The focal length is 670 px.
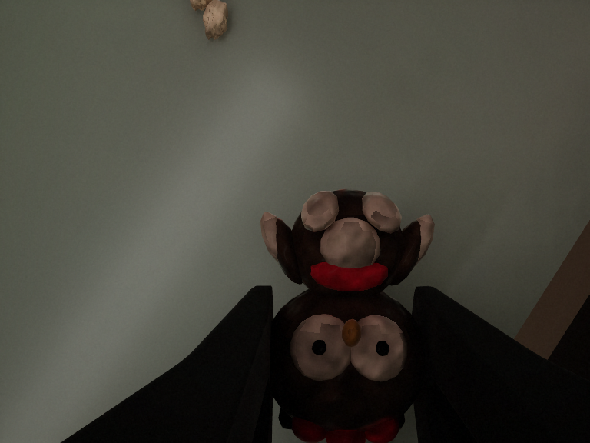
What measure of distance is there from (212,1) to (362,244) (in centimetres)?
9.1

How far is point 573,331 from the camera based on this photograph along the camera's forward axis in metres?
0.816

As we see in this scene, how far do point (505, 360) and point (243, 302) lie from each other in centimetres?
3.7

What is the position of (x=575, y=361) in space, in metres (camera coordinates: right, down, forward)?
(0.318, 0.159, 0.756)

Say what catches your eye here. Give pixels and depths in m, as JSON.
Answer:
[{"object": "brown figurine", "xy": [343, 351], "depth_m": 0.088}]

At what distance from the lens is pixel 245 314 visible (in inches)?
3.42

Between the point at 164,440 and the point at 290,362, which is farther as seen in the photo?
the point at 290,362

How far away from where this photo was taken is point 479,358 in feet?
0.234

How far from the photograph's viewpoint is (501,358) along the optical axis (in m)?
0.071

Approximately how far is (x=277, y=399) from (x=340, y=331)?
1.5 cm

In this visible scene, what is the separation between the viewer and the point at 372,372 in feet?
0.290

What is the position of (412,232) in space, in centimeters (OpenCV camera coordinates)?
(1.7, 0.2, 9.6)

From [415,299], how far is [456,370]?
0.025 metres

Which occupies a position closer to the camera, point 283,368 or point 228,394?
point 228,394

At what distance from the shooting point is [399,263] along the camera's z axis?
0.095m

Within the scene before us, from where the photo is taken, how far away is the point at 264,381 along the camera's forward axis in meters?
0.085

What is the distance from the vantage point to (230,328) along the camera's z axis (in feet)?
0.267
